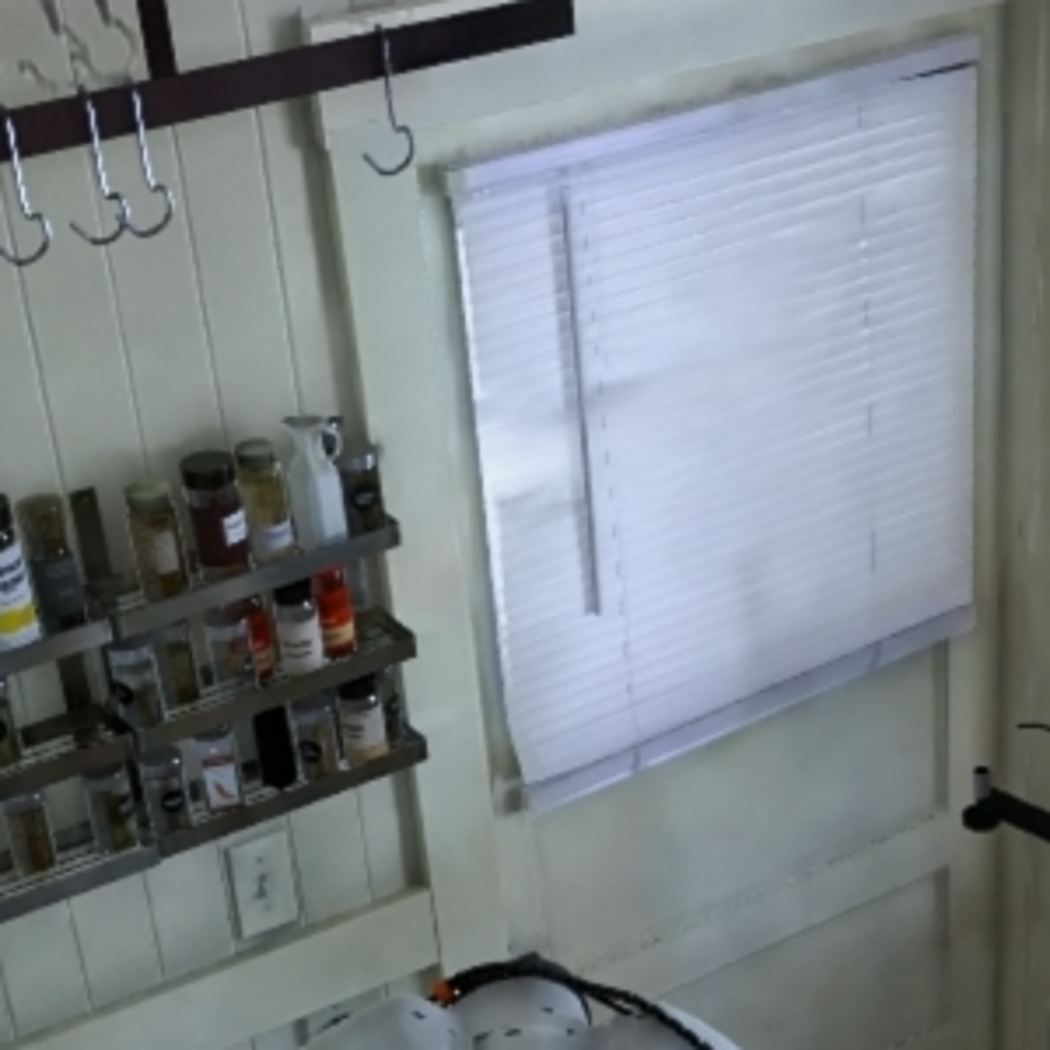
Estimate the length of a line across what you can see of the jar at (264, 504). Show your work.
Actual size ≈ 12.3 cm
Edges: (252, 437), (275, 563)
Size in the image = √((275 - 252)² + (563 - 437)²) = 128 px
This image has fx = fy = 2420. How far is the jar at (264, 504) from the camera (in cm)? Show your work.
Distance from the camera = focal length · actual size / size in the image = 2420 · 12.3 / 128 = 232.5 cm
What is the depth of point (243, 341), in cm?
233.1
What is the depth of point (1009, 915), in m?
3.492
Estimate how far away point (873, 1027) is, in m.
3.483
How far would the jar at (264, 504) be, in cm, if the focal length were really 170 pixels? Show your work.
Distance from the camera = focal length · actual size / size in the image = 170 · 12.3 / 128 = 16.3 cm
